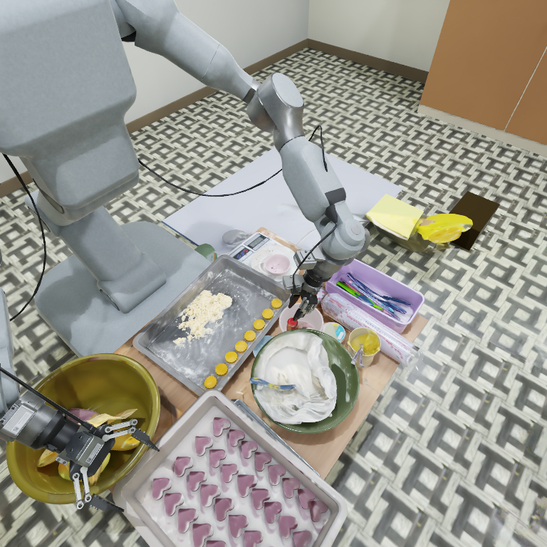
farther item, the grey baking tray located at (166, 342) vs the surface at (326, 541): The grey baking tray located at (166, 342).
the purple heart cookie located at (246, 480) to the grey baking tray located at (166, 342) dist: 0.459 meters.
closer to camera (the white mass located at (294, 349) vs the purple heart cookie located at (246, 480)): The purple heart cookie.
the surface at (288, 479) range from camera: 0.807 meters.
